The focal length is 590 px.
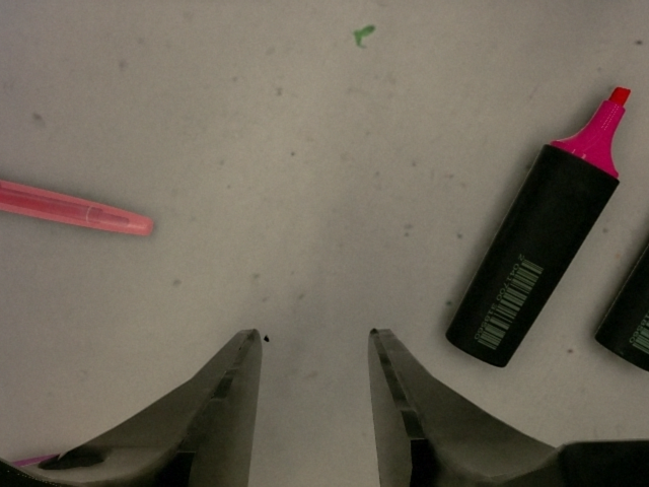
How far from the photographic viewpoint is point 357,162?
20.3cm

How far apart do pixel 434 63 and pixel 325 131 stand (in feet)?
0.143

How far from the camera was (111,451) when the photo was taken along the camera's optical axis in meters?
0.077

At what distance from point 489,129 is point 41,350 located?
177mm

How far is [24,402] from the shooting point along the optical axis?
21.8 cm

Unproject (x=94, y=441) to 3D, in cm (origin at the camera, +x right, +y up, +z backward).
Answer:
(-3.1, -2.7, -8.2)

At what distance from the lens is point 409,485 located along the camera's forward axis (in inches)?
3.32

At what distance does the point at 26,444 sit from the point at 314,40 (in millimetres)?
179

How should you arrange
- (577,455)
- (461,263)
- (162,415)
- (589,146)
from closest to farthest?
(577,455) < (162,415) < (589,146) < (461,263)

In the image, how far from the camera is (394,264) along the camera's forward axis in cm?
20.6

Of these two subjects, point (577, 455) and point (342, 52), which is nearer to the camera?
point (577, 455)

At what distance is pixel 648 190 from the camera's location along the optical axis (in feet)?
0.656

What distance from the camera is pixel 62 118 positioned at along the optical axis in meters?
0.205

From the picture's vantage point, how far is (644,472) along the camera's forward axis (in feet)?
0.112

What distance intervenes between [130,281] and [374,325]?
0.088 m

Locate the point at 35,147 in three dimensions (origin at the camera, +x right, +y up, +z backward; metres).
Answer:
(-0.099, 0.033, -0.206)

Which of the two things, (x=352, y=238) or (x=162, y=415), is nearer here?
(x=162, y=415)

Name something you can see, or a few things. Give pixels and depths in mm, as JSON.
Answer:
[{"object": "thin pink pen", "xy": [88, 211], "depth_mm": 199}]
